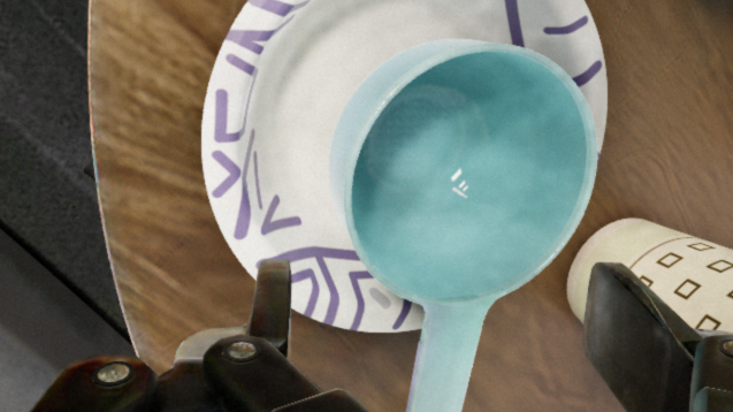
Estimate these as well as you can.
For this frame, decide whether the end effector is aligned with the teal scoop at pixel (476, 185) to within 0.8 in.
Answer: No.
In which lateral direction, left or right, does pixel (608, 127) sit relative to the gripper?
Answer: right
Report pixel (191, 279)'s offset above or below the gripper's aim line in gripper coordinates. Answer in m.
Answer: down: 0.046
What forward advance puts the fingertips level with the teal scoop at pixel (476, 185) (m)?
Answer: 0.130
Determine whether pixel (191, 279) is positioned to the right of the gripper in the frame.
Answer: No.
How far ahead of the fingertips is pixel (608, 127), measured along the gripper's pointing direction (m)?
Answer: 0.159
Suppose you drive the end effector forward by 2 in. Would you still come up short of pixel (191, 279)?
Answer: Yes.
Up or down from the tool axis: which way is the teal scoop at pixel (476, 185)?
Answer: down
